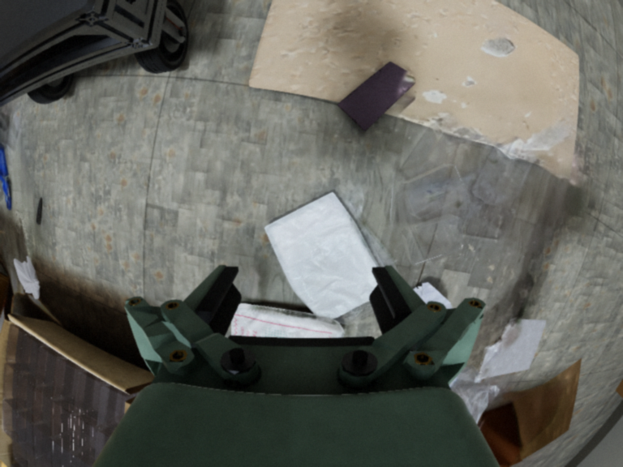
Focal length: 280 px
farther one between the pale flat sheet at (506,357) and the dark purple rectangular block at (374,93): The pale flat sheet
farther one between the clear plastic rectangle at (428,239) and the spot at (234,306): The clear plastic rectangle at (428,239)
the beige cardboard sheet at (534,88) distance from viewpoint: 43.8 cm
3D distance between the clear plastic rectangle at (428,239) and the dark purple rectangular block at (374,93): 29.4 cm
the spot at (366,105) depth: 46.3 cm
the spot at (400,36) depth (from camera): 42.9 cm
